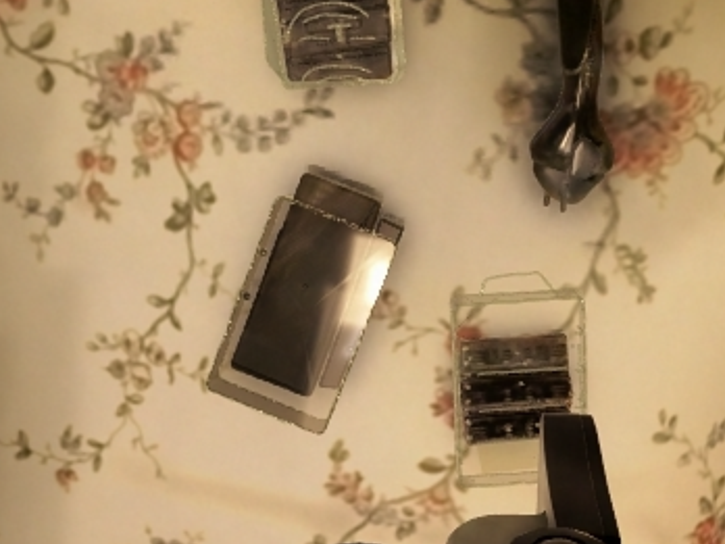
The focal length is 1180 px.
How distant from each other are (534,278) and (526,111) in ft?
0.187

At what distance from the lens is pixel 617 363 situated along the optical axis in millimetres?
412

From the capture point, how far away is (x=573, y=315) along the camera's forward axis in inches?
15.97

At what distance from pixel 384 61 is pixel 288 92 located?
0.118 ft

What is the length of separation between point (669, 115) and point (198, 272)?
0.555ft

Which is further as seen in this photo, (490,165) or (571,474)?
(490,165)

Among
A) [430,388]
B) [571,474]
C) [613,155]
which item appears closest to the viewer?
[571,474]

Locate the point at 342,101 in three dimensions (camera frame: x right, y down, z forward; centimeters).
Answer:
(-0.7, -5.7, 39.7)

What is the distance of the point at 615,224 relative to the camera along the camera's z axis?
400mm

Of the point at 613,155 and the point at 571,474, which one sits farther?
the point at 613,155

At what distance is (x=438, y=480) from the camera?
1.385 ft

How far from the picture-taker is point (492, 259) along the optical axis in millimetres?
402

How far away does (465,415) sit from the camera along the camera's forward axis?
1.335 feet

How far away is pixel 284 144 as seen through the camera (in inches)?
15.88

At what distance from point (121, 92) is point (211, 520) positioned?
15.7cm

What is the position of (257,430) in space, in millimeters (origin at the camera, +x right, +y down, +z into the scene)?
(-37, 56, 425)

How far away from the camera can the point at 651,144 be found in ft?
1.283
